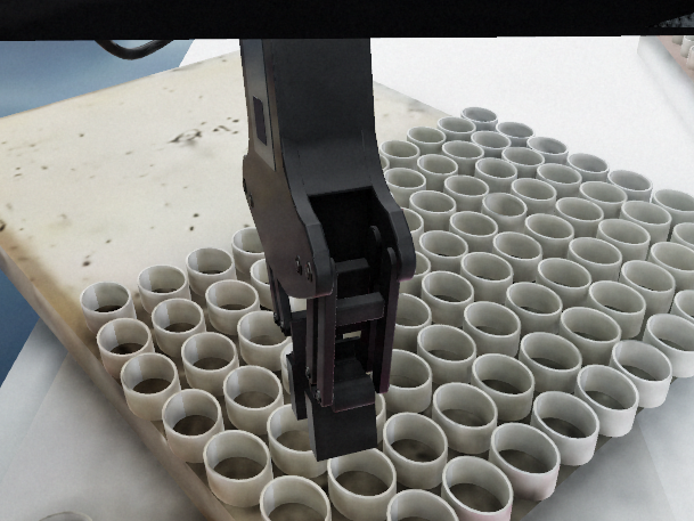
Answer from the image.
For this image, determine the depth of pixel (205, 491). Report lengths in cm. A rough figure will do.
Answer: 37 centimeters, roughly.
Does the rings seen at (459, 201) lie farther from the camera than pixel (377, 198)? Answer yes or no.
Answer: yes
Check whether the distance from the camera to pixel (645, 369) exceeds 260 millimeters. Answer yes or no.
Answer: yes
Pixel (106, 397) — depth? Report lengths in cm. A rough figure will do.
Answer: I'd say 46 centimeters.
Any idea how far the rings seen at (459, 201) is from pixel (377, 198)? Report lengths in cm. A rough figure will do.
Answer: Somewhere around 37 centimeters.
